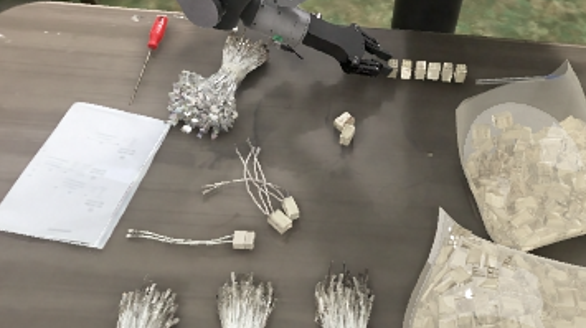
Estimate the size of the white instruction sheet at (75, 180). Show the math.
Physical size ≈ 20.7 cm
Endpoints: (43, 237), (117, 109)
Size in the image = √((117 − 43)² + (237 − 109)²) = 148 px
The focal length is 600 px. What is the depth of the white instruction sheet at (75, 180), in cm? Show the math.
Depth = focal length × physical size ÷ size in the image = 600 × 20.7 ÷ 148 = 83.9 cm
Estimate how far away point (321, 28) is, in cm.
90.2
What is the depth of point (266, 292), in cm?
72.6
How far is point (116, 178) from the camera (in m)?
0.801
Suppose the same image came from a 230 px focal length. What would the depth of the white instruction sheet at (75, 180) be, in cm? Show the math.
Depth = focal length × physical size ÷ size in the image = 230 × 20.7 ÷ 148 = 32.2 cm
